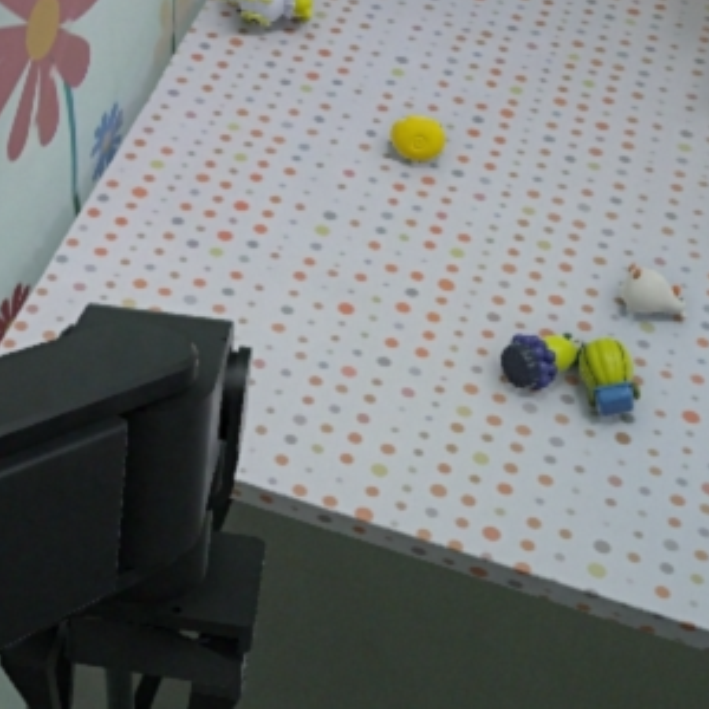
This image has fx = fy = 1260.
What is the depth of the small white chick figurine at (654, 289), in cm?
79.0
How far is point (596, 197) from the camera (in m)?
0.877
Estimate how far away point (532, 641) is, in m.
1.437
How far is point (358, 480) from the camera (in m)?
0.715
